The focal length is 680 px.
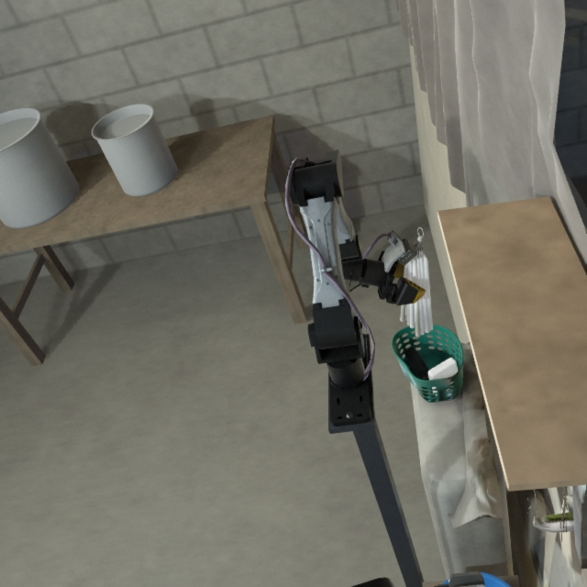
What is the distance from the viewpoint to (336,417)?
116.0 centimetres

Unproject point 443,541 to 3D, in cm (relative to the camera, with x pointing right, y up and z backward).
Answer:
(38.7, -64.0, -174.5)

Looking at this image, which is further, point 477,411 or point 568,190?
point 477,411

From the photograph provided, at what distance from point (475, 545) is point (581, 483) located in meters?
1.240

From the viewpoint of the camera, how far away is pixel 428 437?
1631mm

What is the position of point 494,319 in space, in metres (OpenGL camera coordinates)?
(0.221, -0.029, -0.742)

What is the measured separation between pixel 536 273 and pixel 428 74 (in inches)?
44.97

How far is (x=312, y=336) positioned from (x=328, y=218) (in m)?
0.205

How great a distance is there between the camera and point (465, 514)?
152.5 cm

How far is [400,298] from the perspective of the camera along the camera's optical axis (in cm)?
147.9

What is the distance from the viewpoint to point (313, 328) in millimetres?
1159

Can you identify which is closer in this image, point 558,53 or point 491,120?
point 558,53

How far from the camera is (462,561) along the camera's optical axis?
1784mm

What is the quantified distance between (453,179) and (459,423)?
596mm

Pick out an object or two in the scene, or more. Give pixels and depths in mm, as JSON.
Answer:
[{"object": "green plastic basket", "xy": [426, 352], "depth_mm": 1800}]

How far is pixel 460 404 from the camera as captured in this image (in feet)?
5.463

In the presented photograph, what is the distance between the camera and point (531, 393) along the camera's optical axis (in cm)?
66.4

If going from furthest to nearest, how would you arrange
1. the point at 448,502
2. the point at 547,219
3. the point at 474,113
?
the point at 448,502
the point at 474,113
the point at 547,219
